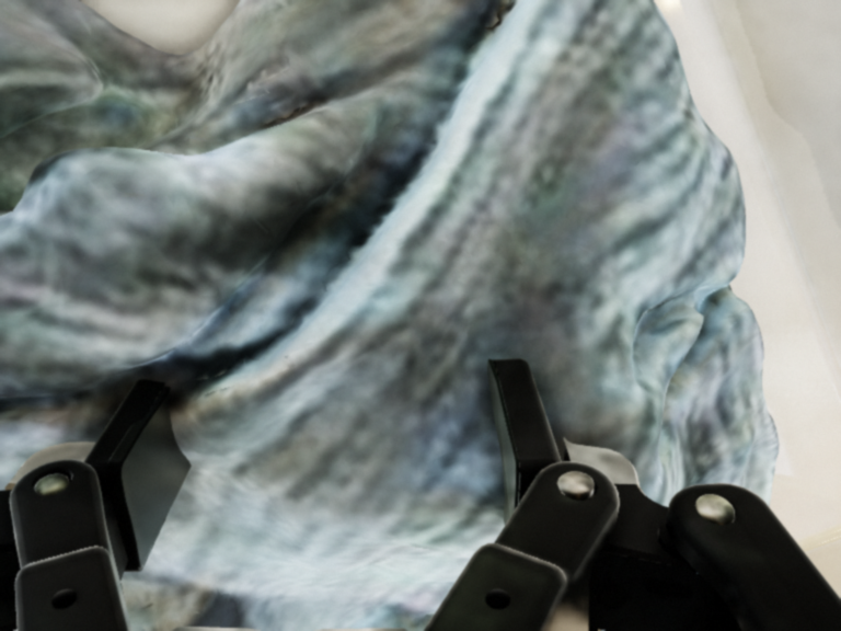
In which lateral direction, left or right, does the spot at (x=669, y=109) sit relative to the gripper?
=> Right
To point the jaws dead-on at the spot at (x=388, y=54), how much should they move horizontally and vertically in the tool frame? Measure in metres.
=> 0.009 metres to the right and 0.057 metres up
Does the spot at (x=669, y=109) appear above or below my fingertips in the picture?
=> Above
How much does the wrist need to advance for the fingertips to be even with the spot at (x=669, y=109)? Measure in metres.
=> 0.019 metres
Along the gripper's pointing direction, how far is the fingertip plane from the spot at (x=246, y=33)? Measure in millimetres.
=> 39 millimetres
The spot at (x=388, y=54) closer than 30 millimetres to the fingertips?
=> No
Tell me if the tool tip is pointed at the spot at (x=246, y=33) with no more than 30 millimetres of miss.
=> No
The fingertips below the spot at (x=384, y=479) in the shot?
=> No
